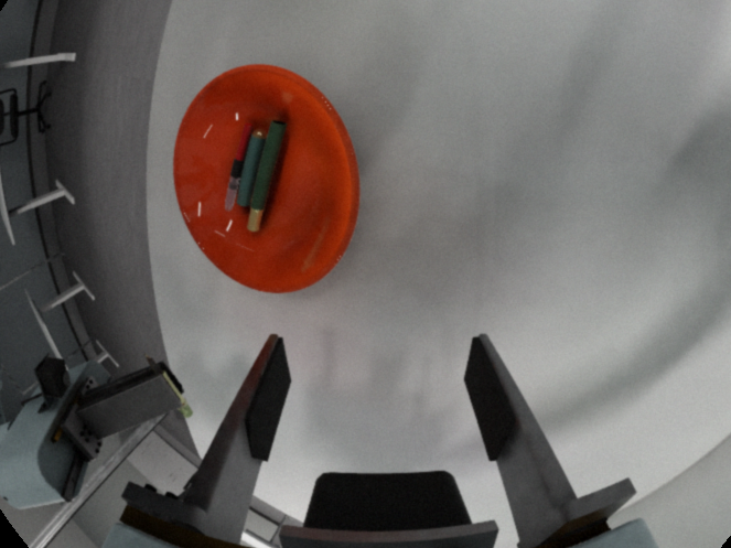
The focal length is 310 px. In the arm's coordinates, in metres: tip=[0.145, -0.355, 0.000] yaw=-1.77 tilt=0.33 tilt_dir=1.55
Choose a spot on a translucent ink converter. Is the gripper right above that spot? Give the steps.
Translucent ink converter: pixel (233, 184)
Spot straight below the gripper: (418, 277)
Gap right in the image ≈ -0.137 m
Gap up in the image ≈ 0.065 m
Image right, in the arm's axes = (cos(yaw), sin(yaw)) = (cos(-1.77), sin(-1.77)) = (-0.198, -0.980)
Image up, in the arm's axes = (-sin(yaw), cos(yaw)) = (0.980, -0.198)
Move = gap right × image right + gap up × image up = -0.137 × (-0.198, -0.980) + 0.065 × (0.980, -0.198) = (0.091, 0.121) m
Goal = tip + move = (0.145, -0.355) + (0.091, 0.121) = (0.236, -0.234) m
Length of the move = √(0.091² + 0.121²) = 0.151 m
Lined up (within 0.02 m)? 0.151 ≥ 0.02, so no
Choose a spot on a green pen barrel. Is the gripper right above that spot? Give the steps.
Green pen barrel: pixel (256, 207)
Spot straight below the gripper: (418, 277)
Gap right in the image ≈ -0.115 m
Gap up in the image ≈ 0.048 m
Image right, in the arm's axes = (cos(yaw), sin(yaw)) = (cos(-1.77), sin(-1.77)) = (-0.198, -0.980)
Image up, in the arm's axes = (-sin(yaw), cos(yaw)) = (0.980, -0.198)
Move = gap right × image right + gap up × image up = -0.115 × (-0.198, -0.980) + 0.048 × (0.980, -0.198) = (0.070, 0.103) m
Goal = tip + move = (0.145, -0.355) + (0.070, 0.103) = (0.215, -0.252) m
Length of the move = √(0.070² + 0.103²) = 0.125 m
Lined up (within 0.02 m)? 0.125 ≥ 0.02, so no
